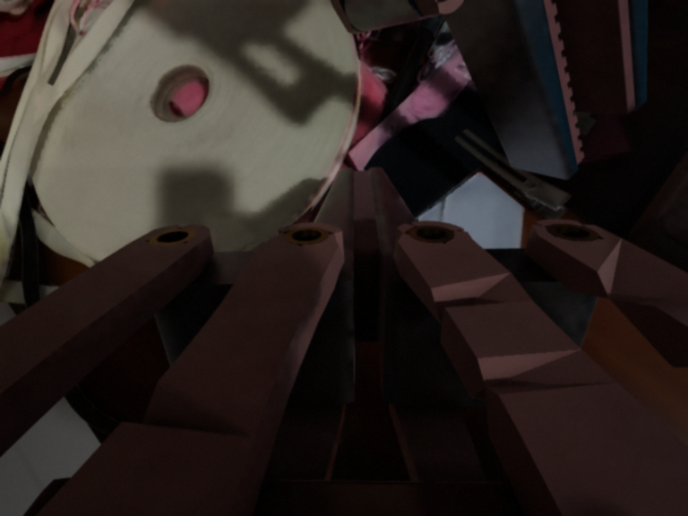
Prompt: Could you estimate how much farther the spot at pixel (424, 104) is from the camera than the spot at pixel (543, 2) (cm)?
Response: 8.3

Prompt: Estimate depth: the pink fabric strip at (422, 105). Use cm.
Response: 15.7

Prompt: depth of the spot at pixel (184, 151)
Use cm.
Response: 16.5

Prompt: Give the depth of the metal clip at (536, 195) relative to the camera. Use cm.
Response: 13.8

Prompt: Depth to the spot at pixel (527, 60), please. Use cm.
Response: 7.9

